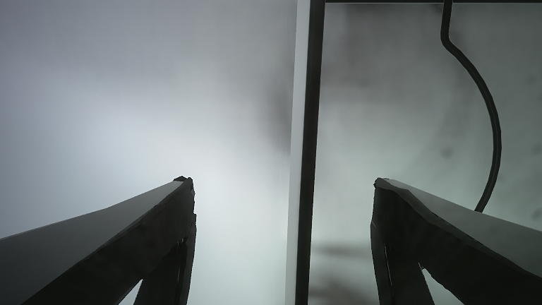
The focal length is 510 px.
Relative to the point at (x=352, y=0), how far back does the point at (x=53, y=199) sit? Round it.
4 cm.
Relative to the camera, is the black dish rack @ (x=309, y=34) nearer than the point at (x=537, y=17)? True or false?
True.
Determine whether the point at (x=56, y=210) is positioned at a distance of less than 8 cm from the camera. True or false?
False.
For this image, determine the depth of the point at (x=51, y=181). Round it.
16 cm.
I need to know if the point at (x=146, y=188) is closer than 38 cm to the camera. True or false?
True.
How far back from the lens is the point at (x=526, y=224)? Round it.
16 cm.
